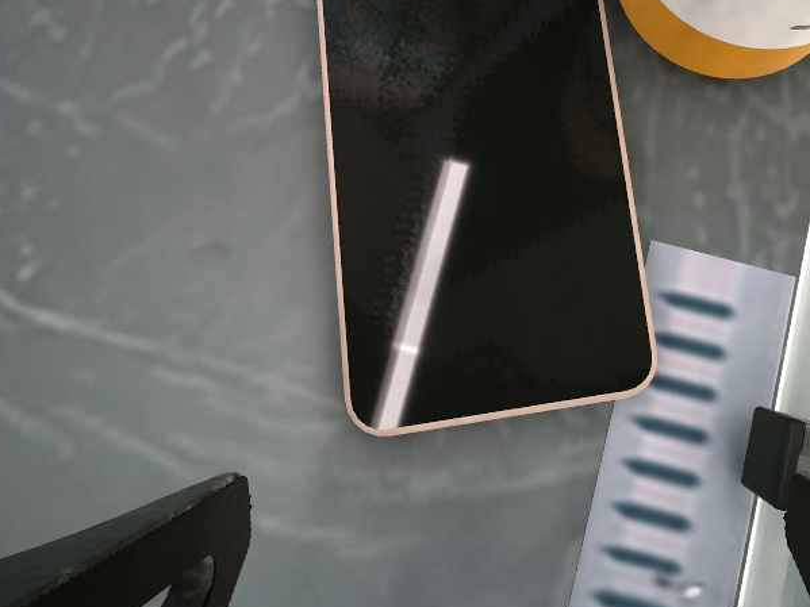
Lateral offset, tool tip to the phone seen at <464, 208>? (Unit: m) 0.01 to the left
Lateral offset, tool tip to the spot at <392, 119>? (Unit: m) 0.03 to the left
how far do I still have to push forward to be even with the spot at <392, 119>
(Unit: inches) 3
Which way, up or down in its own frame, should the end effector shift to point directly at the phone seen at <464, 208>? up
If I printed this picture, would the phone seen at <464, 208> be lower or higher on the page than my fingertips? higher
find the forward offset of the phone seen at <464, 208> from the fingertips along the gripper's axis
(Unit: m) 0.06
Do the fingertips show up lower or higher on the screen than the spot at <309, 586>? higher
